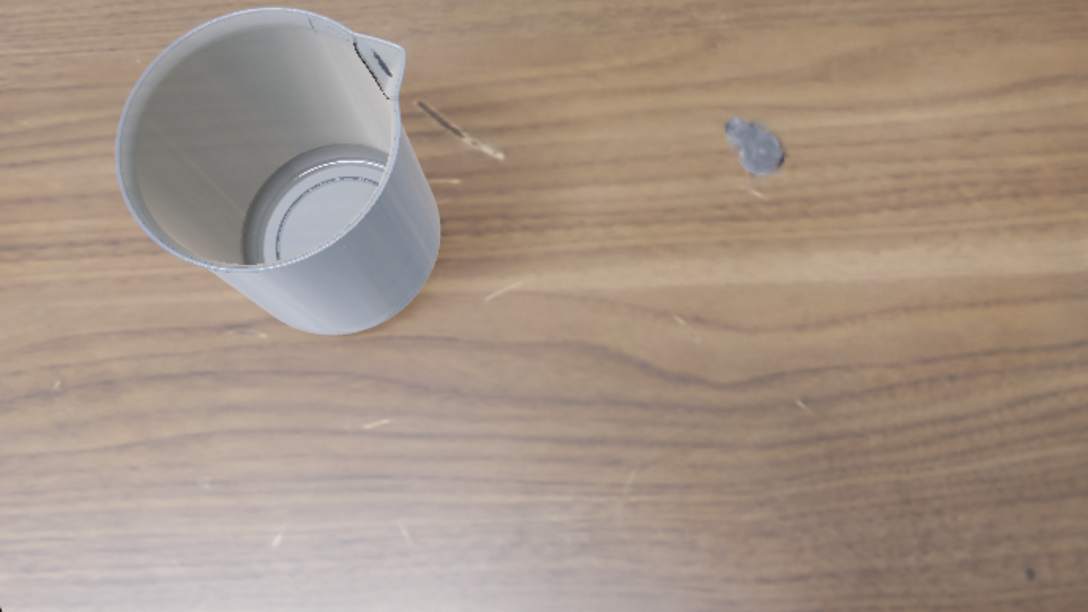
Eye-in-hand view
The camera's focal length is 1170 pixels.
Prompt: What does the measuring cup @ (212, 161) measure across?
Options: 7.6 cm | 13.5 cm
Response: 7.6 cm

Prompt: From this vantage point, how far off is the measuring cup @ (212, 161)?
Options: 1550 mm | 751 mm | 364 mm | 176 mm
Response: 364 mm

